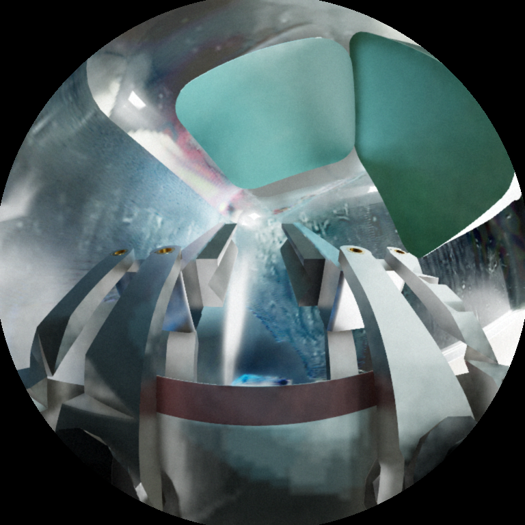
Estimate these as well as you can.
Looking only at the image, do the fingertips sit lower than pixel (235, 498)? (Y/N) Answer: N
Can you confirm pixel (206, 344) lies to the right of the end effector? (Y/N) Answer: N
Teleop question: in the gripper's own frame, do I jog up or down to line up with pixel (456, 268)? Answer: down
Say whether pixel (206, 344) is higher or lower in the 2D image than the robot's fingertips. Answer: lower
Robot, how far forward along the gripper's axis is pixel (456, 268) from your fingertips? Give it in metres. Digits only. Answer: 0.012
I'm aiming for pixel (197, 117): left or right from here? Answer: left
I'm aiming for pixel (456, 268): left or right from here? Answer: right
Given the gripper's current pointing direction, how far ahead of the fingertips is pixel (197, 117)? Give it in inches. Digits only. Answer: 0.4
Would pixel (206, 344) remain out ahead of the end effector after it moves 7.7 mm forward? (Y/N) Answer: Y
